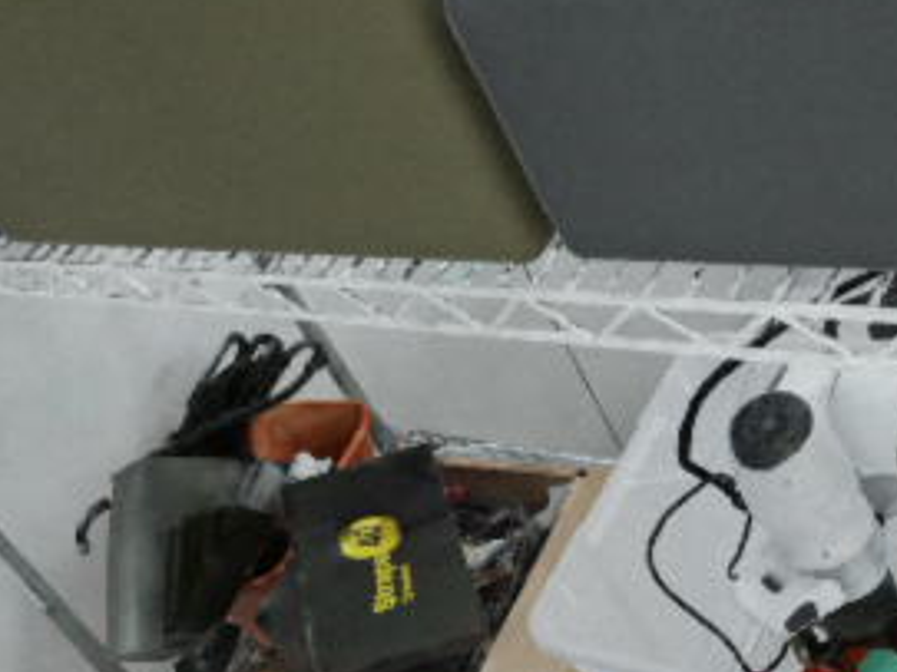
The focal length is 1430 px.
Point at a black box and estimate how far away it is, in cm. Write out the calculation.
Pixel: (402, 594)
Edges: (298, 589), (459, 543)
Apparent span = sqrt((459 - 298)^2 + (589 - 543)^2) = 167 px
True span: about 16.5 cm
Distance from the camera = focal length * true span / apparent span = 1430 * 16.5 / 167 = 141.3 cm
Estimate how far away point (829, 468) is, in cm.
110.9
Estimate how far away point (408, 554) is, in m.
1.406
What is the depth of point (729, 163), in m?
0.552
